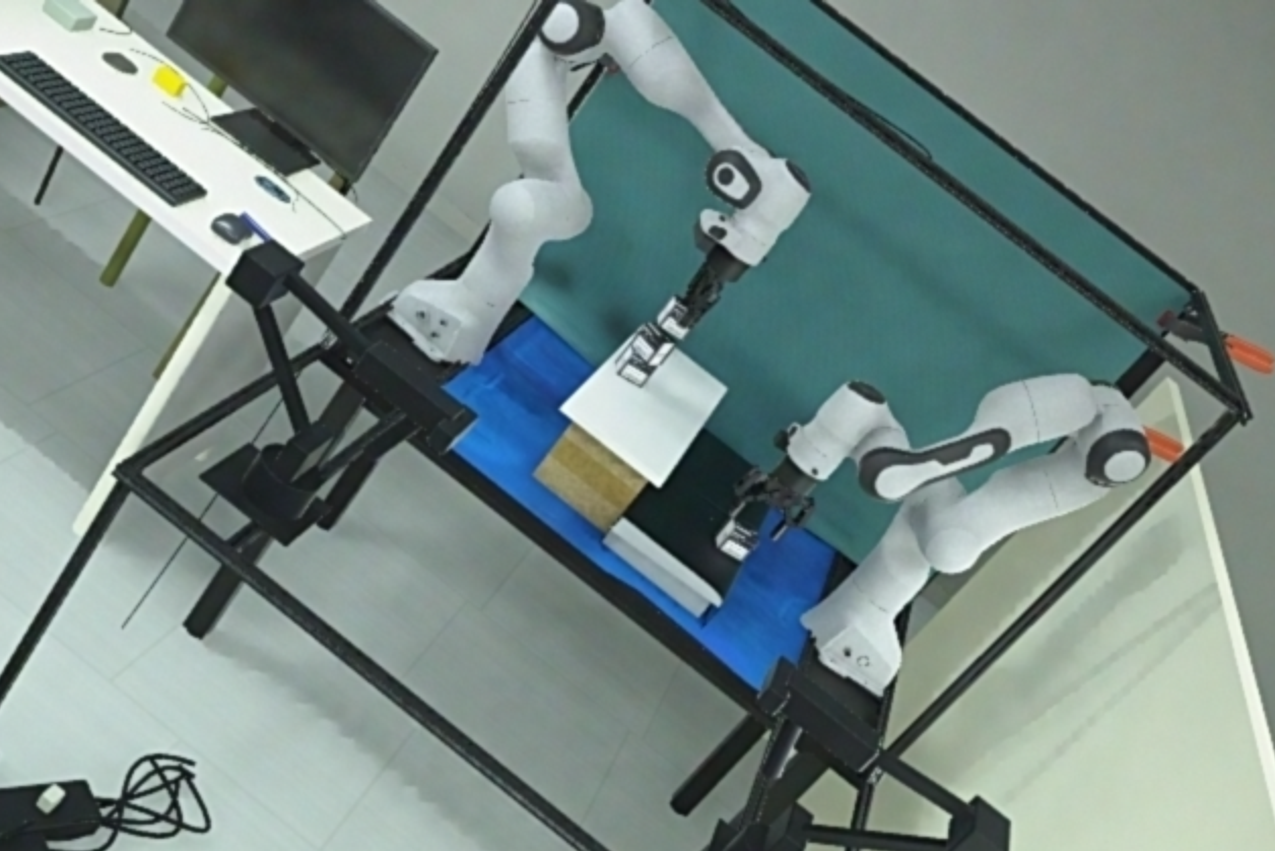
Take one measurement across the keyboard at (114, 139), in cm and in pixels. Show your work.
True size: about 43.4 cm
Edges: (8, 54), (192, 201)
Size in the image = sqrt((192 - 8)^2 + (201 - 54)^2) = 236 px
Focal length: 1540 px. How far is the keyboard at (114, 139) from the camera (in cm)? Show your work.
Depth = focal length * true size / size in the image = 1540 * 43.4 / 236 = 283.2 cm
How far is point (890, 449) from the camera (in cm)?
260.8
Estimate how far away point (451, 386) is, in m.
2.840
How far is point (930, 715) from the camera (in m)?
2.563
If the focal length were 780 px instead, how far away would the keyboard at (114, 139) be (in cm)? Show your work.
Depth = focal length * true size / size in the image = 780 * 43.4 / 236 = 143.4 cm
